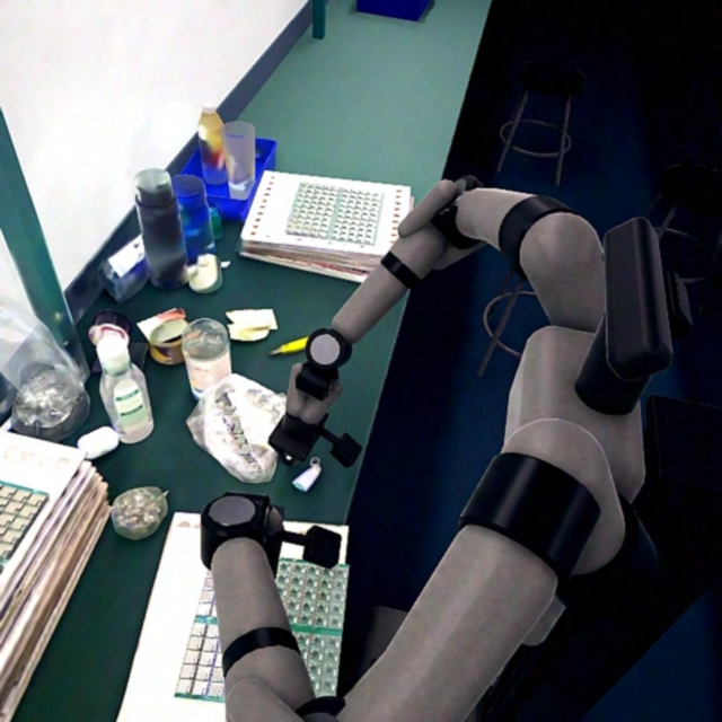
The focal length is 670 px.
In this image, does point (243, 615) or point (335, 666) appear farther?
point (335, 666)

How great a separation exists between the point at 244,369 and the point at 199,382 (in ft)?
0.430

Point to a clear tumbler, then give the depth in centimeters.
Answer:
(238, 175), 168.6 centimeters

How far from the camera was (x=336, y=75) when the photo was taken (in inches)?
91.86

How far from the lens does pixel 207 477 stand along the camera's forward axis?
1174 mm

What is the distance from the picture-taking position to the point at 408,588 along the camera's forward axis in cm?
183.7

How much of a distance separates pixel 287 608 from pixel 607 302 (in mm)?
688

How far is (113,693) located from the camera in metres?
0.925

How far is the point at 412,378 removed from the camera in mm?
2376

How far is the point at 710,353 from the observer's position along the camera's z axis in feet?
8.398

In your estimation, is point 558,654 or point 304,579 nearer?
point 558,654

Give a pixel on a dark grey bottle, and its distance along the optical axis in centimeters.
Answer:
[161,245], 142.2 centimeters

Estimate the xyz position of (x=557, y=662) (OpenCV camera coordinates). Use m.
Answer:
(0.282, 0.432, 0.966)

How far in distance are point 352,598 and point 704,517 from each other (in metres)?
1.290

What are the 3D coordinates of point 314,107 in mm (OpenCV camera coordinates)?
(-149, -809, 2155)

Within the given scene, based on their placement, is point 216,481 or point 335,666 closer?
point 335,666

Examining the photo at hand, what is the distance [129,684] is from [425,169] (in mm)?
1501

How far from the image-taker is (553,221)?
2.287ft

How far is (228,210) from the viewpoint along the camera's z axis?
66.01 inches

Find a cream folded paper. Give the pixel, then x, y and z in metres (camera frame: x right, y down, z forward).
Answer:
[245, 331], at (-0.241, -0.062, 1.405)
